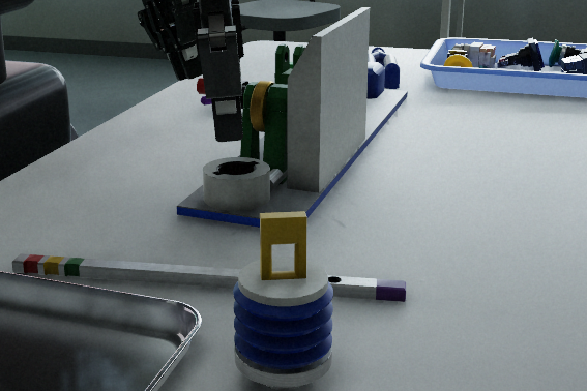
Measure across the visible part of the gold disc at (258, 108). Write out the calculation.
True size: about 4.6 cm
Edge pixels: (255, 130), (264, 80)
Size in the image = sqrt((264 - 255)^2 + (130 - 80)^2) = 51 px
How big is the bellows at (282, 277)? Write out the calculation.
True size: about 9.7 cm
Edge pixels: (281, 212), (284, 389)
Size in the image = sqrt((284 - 281)^2 + (389 - 212)^2) = 177 px
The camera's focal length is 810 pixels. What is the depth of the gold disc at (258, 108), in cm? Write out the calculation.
Depth = focal length * true size / size in the image = 810 * 4.6 / 51 = 73.1 cm
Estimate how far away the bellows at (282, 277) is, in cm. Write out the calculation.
Depth = focal length * true size / size in the image = 810 * 9.7 / 177 = 44.4 cm
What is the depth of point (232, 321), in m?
0.529
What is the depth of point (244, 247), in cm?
63.5
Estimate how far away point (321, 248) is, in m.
0.631
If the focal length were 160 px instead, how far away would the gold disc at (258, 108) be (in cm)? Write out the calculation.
Depth = focal length * true size / size in the image = 160 * 4.6 / 51 = 14.4 cm
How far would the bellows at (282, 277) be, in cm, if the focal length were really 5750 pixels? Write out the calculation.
Depth = focal length * true size / size in the image = 5750 * 9.7 / 177 = 315.1 cm
